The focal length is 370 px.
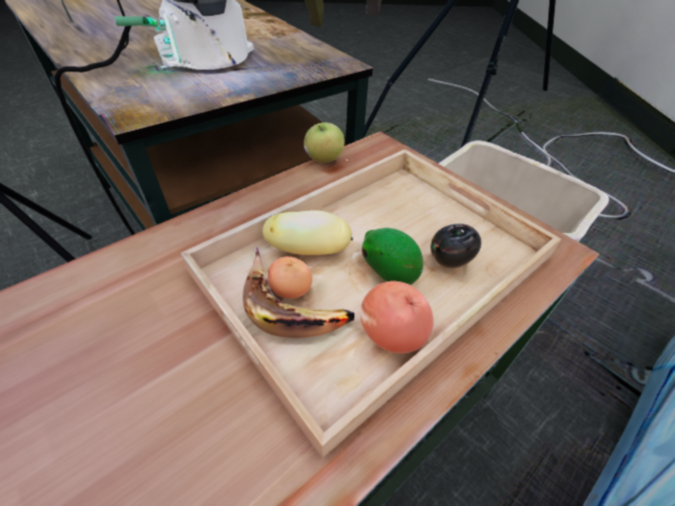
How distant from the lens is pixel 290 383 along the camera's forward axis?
0.384 metres

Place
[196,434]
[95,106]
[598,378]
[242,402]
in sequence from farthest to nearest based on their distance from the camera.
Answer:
[598,378] → [95,106] → [242,402] → [196,434]

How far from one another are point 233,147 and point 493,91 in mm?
1814

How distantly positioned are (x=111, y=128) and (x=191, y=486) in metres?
0.507

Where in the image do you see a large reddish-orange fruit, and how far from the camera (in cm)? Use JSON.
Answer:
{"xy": [397, 310], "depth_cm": 36.9}

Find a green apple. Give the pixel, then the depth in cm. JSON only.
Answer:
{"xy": [322, 146], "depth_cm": 63.1}

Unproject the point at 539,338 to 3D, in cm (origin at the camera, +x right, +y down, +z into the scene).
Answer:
(54.0, 23.0, 99.0)

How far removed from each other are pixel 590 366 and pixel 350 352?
83.8cm

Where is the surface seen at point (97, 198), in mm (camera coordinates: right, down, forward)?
(-874, -198, 1348)

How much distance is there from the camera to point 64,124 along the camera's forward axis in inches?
67.46

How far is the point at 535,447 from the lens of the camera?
2.631 ft

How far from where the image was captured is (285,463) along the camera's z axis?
33.6 centimetres

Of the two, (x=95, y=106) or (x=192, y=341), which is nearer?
(x=192, y=341)

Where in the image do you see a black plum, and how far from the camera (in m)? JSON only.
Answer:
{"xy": [448, 240], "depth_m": 0.462}

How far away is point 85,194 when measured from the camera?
4.473 feet

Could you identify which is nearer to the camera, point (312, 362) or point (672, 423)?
point (312, 362)

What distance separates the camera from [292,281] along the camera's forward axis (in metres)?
0.429

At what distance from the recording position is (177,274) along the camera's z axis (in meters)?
0.486

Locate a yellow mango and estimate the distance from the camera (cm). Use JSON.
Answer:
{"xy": [312, 225], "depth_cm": 47.5}

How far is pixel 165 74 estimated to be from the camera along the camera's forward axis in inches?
27.49

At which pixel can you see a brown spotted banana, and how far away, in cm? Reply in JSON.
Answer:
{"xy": [258, 303], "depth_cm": 41.3}

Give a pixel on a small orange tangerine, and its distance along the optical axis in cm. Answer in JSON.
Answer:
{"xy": [292, 283], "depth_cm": 42.9}

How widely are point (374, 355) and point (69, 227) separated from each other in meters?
1.093
